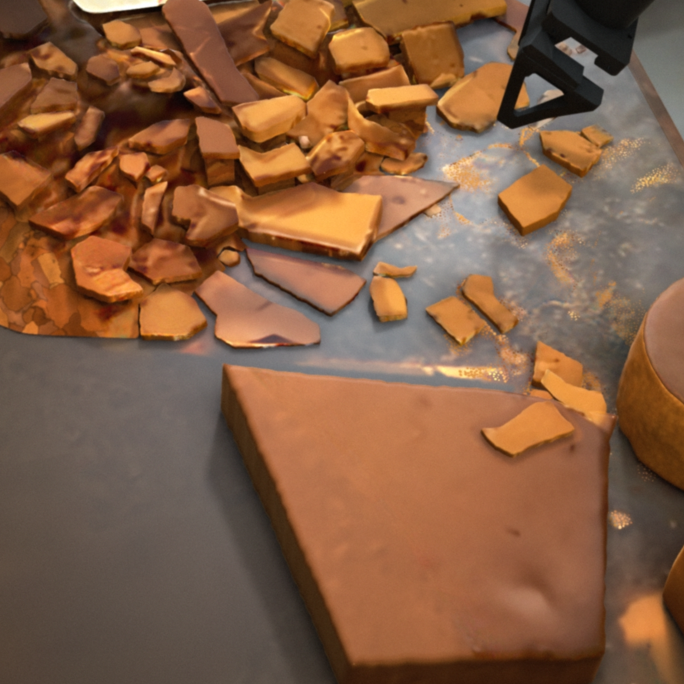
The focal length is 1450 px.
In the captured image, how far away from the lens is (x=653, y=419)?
2.959ft

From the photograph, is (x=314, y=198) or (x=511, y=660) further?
(x=314, y=198)

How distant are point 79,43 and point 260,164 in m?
0.168

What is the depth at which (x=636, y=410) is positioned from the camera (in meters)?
0.919

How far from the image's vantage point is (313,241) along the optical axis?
1.024m

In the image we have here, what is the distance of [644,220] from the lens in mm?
1069

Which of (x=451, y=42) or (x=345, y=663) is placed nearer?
(x=345, y=663)

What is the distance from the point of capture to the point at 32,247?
1.007m

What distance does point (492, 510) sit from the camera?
0.862 m

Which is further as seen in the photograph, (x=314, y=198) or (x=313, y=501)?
(x=314, y=198)

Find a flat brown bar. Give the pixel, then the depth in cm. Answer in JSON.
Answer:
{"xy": [186, 13], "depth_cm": 108.9}

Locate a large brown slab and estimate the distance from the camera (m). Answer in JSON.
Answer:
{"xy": [419, 514], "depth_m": 0.859}

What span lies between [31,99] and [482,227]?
1.116ft

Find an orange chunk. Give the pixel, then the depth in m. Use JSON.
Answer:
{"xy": [398, 100], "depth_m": 1.075}

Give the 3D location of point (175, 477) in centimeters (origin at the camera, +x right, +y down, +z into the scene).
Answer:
(-10.6, 8.6, 92.1)

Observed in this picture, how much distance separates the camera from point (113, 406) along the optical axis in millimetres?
951

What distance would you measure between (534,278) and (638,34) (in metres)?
1.495

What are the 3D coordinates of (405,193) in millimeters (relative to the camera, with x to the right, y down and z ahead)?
(47, -109, 1068)

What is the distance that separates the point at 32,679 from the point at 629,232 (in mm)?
528

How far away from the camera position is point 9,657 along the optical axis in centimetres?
84.3
